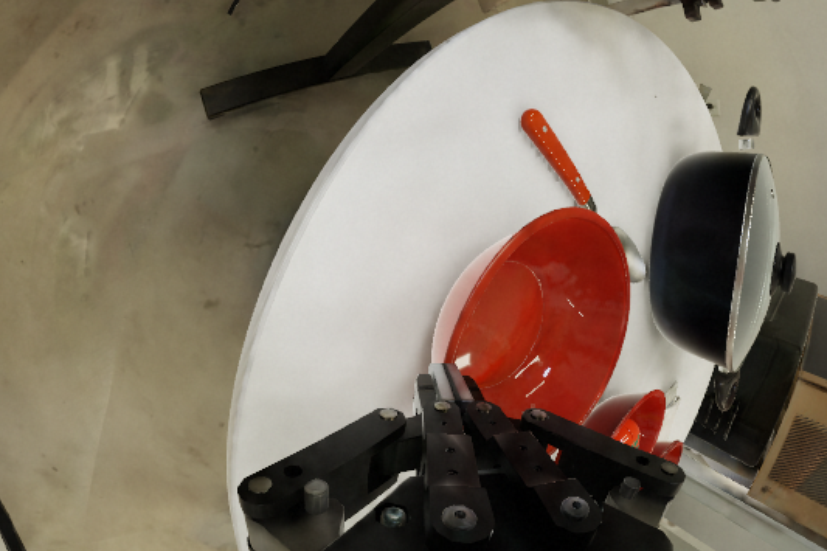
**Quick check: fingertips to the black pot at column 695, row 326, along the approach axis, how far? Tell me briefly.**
It's 12.5 cm.

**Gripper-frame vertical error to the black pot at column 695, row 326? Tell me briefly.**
It's 2.1 cm down.

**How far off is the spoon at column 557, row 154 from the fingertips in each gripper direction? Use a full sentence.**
It's 9.4 cm to the right, 11.5 cm up and 9.6 cm forward.

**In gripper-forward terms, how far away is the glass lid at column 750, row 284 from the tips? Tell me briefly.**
Roughly 8.1 cm.

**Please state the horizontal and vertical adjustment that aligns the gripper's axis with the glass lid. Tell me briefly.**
Jog 31.5 cm to the right and 3.3 cm up.

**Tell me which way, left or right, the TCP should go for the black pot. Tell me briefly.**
That's right.

